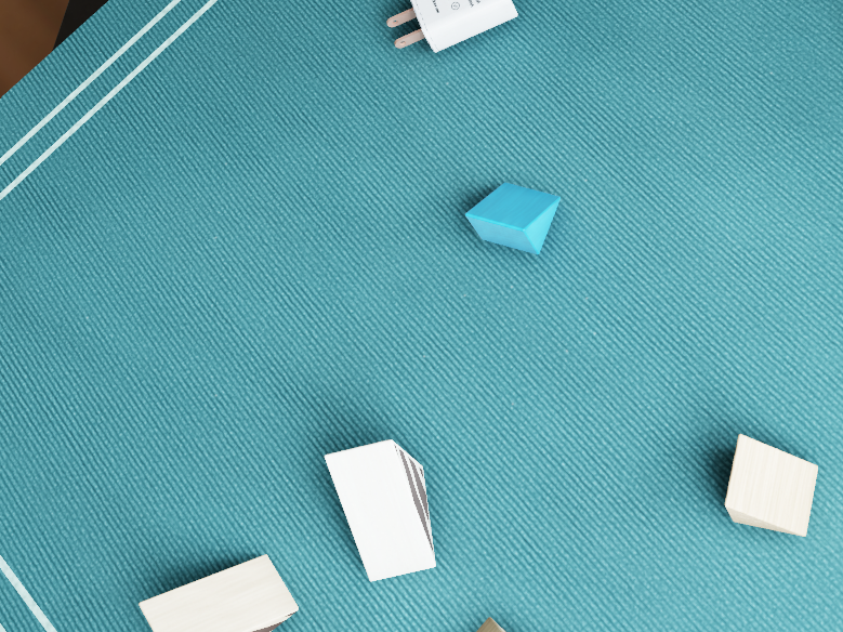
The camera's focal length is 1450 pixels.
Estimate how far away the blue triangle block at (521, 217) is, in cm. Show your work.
Physical size ≈ 3.3 cm
Edges: (476, 205), (549, 225)
Apparent size = sqrt((549 - 476)^2 + (225 - 205)^2) = 76 px
Depth = focal length * physical size / apparent size = 1450 * 3.3 / 76 = 63.0 cm
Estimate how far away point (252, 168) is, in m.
0.67
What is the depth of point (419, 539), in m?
0.57
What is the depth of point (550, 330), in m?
0.60
